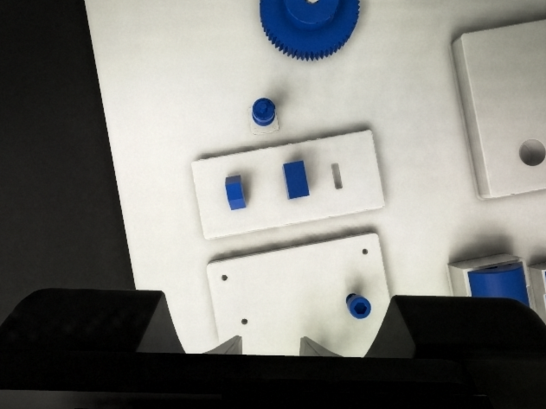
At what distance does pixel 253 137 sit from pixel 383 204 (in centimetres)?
9.4

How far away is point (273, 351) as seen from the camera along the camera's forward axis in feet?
0.789

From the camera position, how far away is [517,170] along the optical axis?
24.0 cm

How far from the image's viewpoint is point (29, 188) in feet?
0.828

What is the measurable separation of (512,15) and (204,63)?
0.207 m

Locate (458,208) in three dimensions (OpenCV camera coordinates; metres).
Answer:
(0.122, 0.003, 0.253)

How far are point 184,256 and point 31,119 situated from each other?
0.136 m

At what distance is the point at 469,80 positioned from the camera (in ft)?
0.789

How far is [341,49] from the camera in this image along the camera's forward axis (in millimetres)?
252

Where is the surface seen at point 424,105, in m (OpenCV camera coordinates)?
(0.100, -0.065, 0.253)

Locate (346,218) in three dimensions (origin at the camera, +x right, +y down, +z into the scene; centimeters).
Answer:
(4.8, 0.9, 25.1)

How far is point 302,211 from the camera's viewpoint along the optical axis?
0.242 metres

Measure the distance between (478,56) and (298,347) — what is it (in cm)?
21.5

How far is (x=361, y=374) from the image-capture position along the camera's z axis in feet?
0.139

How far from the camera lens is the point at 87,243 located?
253 mm

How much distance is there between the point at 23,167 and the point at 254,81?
16.2 centimetres

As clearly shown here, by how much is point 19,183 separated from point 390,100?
0.251 metres

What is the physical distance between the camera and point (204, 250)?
24.8cm
